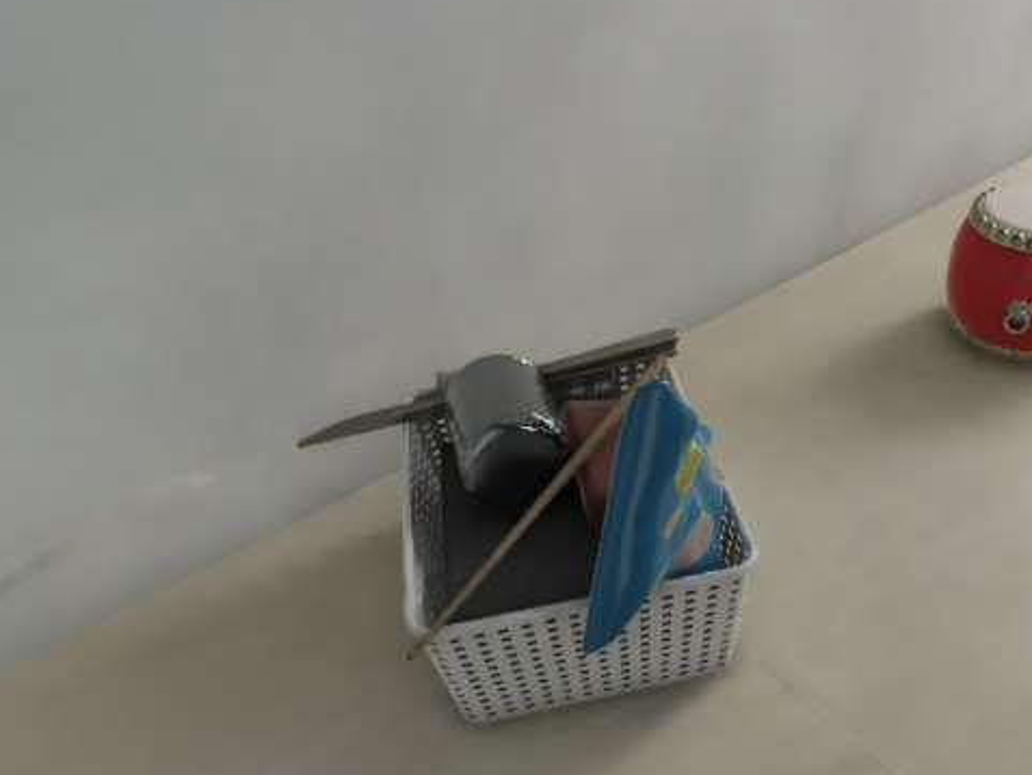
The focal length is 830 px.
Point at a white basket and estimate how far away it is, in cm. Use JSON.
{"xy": [552, 700], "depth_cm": 45.4}
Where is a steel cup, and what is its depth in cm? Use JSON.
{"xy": [492, 447], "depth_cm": 43.9}
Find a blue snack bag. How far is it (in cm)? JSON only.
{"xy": [676, 477], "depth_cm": 36.5}
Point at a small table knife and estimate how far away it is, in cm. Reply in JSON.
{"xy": [622, 347], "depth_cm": 53.5}
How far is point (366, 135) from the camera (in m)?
0.491
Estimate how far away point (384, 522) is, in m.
0.580
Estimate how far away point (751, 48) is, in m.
0.640
